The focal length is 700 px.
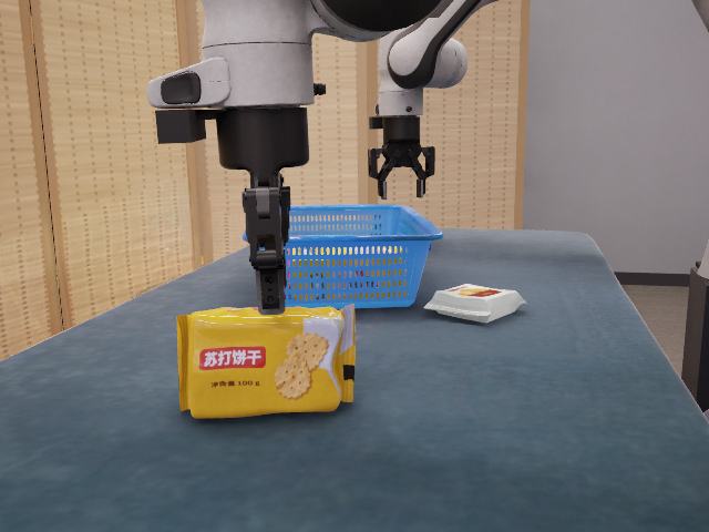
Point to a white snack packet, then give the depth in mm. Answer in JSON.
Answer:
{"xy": [463, 298], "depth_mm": 884}

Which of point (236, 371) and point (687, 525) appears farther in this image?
point (236, 371)

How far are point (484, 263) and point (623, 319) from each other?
38.1cm

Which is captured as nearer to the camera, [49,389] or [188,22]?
[49,389]

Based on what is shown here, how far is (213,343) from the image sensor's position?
1.924ft

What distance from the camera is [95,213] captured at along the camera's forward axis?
5.671 feet

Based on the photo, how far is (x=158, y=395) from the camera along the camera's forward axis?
65.9 centimetres

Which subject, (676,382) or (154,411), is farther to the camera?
(676,382)

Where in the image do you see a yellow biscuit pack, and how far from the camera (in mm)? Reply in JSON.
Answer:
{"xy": [268, 370], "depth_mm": 593}

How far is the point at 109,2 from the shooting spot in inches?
67.51

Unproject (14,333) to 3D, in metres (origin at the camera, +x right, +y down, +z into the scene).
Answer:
(-0.746, 0.147, 1.534)

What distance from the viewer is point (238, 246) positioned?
82.64 inches

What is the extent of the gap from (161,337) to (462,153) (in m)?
1.510

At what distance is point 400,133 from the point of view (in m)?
1.381

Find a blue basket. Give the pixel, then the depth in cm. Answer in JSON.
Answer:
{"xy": [412, 238], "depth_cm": 89.8}

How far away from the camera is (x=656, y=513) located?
45.1 centimetres

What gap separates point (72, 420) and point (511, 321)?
0.525 meters

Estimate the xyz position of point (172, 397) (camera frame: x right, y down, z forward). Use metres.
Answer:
(-0.171, 0.123, 0.653)

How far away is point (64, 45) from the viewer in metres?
1.608

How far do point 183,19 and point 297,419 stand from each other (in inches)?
64.48
